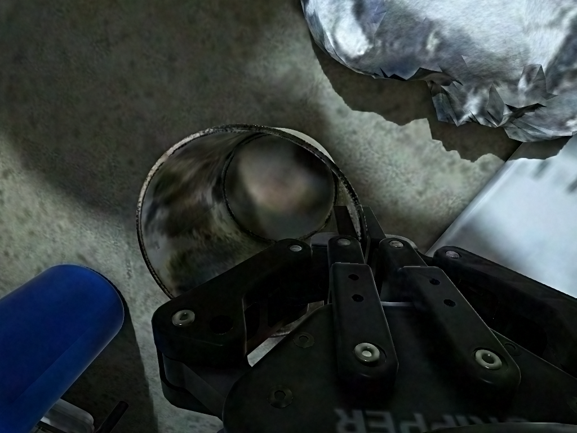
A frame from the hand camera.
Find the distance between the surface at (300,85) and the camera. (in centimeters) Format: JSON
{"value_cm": 22.7}
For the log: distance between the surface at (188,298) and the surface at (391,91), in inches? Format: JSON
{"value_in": 7.5}
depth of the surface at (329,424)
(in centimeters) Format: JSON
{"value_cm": 6.2}
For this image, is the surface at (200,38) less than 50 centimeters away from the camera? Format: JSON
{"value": true}
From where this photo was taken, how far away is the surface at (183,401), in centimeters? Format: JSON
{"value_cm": 8.8}
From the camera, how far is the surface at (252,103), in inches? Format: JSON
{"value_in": 9.3}
